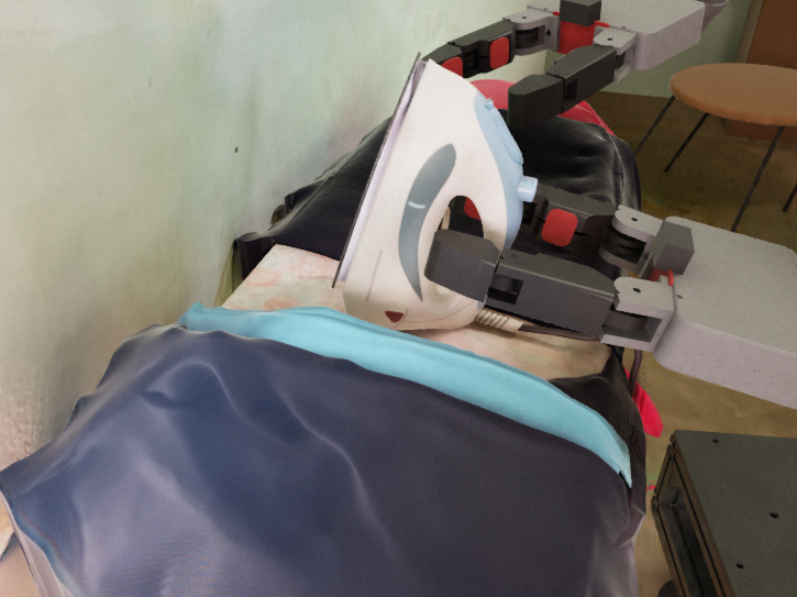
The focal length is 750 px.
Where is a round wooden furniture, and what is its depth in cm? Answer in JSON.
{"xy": [757, 115], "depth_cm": 220.6}
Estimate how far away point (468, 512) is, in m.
0.480
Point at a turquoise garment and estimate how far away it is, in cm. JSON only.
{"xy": [555, 412], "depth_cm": 55.0}
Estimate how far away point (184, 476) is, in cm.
48.3
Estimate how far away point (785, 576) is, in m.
0.992
